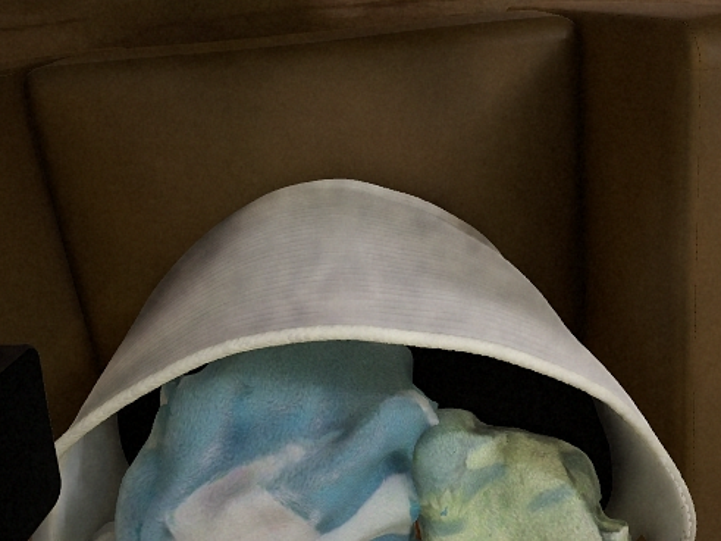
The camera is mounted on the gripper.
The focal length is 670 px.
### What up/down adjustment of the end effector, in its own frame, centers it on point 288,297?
Down: 5.0 inches

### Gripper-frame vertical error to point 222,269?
Down: 5.6 inches

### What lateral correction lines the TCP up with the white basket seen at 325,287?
Left: 2.6 inches

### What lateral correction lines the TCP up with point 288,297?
Left: 3.4 inches

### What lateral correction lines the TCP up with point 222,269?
Left: 6.0 inches

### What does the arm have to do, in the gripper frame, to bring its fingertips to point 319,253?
Left: 3.1 inches, down: 4.8 inches and forward: 14.2 inches

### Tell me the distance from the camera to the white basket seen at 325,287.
About 16.5 inches

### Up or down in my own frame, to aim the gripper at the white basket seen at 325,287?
Down

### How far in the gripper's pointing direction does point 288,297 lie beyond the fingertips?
About 11.6 inches

